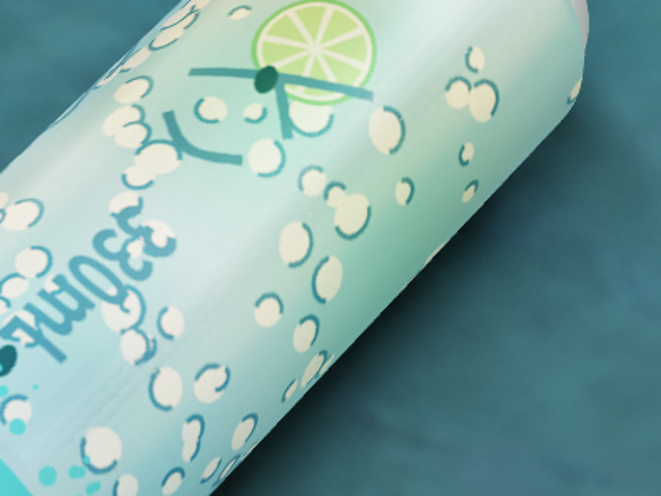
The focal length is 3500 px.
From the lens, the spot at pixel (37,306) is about 49.9 cm away.
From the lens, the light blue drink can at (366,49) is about 53.2 cm away.
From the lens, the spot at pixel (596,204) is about 58.4 cm away.
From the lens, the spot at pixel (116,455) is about 49.8 cm away.
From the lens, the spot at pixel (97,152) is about 51.8 cm away.
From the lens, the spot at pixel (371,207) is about 52.8 cm away.
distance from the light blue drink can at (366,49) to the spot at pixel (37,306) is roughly 6.9 cm
